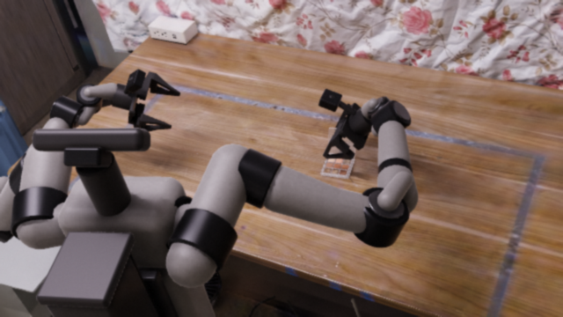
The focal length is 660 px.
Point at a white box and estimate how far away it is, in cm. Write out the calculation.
Location: (159, 31)
Endpoints: (147, 25), (197, 34)
Apparent span = sqrt((197 - 147)^2 + (34 - 25)^2) = 51 px
True span ≈ 15.8 cm
Depth = focal length * true span / apparent span = 660 * 15.8 / 51 = 204.5 cm
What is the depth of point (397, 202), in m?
1.091
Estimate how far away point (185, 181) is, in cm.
161.4
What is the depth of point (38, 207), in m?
1.092
